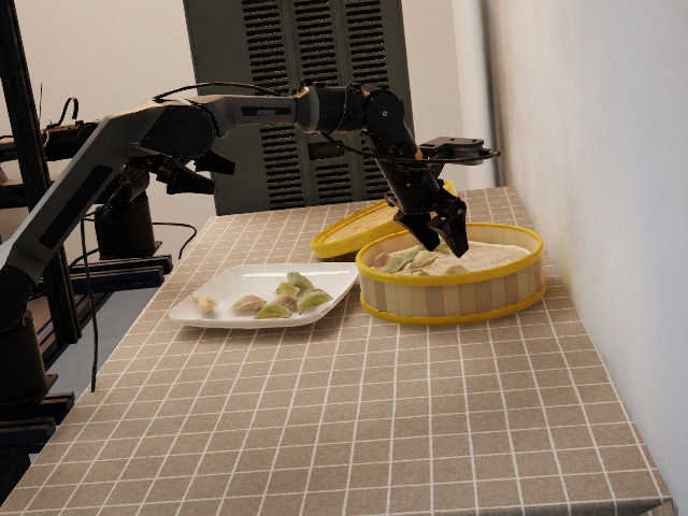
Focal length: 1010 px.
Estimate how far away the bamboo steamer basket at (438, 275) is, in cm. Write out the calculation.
Actual span ~ 25.3 cm
Opposite edges: (360, 285), (542, 264)
Span in the image = sqrt((542 - 360)**2 + (285 - 264)**2) = 183 px
Depth = focal length * actual span / span in the image = 1010 * 25.3 / 183 = 139.6 cm
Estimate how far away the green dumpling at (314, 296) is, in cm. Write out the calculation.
Actual span ~ 4.8 cm
Opposite edges: (296, 306), (325, 292)
Span in the image = sqrt((325 - 296)**2 + (306 - 292)**2) = 32 px
Depth = focal length * actual span / span in the image = 1010 * 4.8 / 32 = 151.5 cm
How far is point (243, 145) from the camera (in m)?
2.109
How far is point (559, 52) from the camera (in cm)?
127.8
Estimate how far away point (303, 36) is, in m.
2.056
